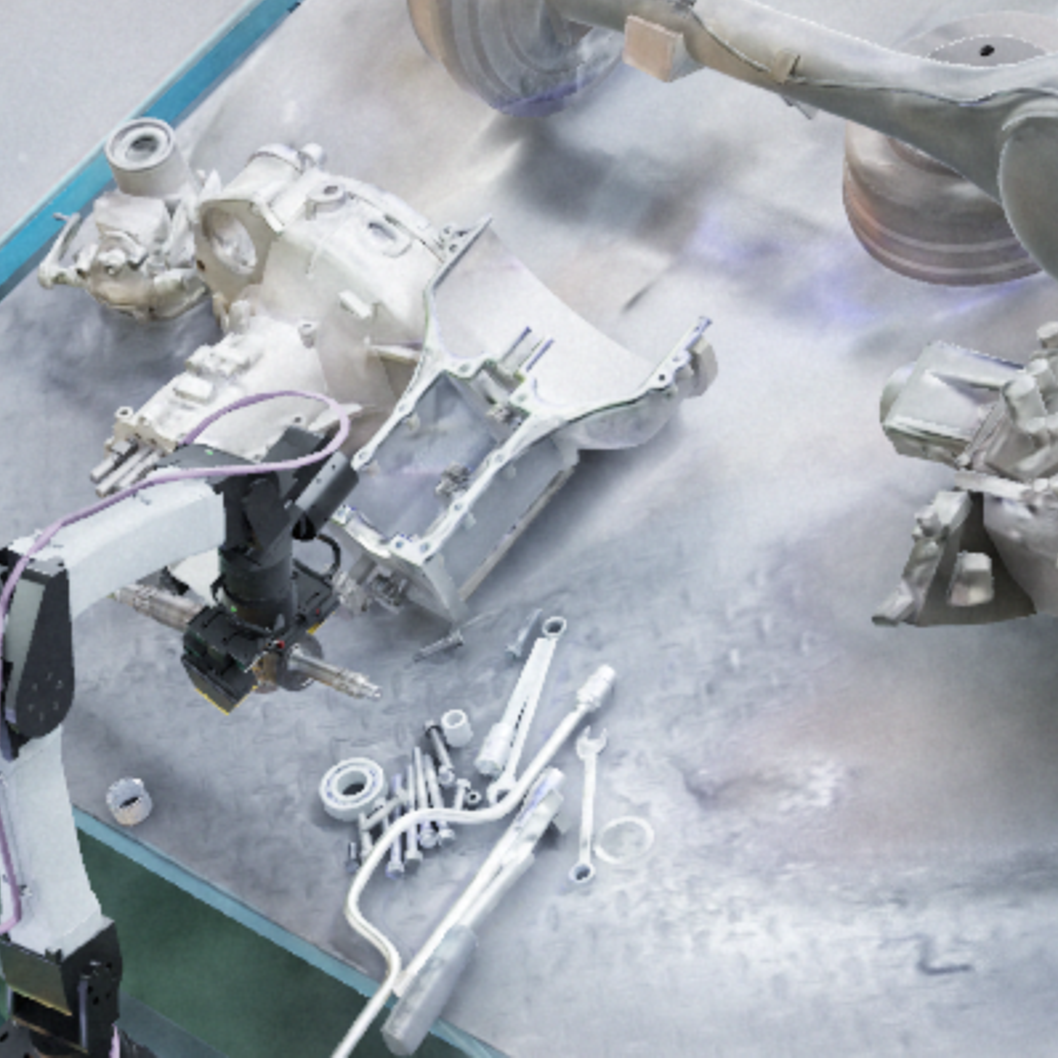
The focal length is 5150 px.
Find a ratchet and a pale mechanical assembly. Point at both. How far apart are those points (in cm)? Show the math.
Ratchet: pixel (416, 1014), depth ~ 384.3 cm
Pale mechanical assembly: pixel (131, 219), depth ~ 449.9 cm
Gap across the image ~ 63.5 cm
Depth gap = 449.9 - 384.3 = 65.6 cm
Distance = sqrt(gap across the image**2 + depth gap**2) = sqrt(63.5**2 + 65.6**2) = 91.3 cm
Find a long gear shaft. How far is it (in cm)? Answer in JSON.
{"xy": [267, 668], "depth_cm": 401.5}
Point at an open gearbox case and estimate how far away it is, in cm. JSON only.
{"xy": [511, 346], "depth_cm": 418.3}
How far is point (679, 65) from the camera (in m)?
4.348
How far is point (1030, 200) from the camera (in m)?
4.021
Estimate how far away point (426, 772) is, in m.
4.045
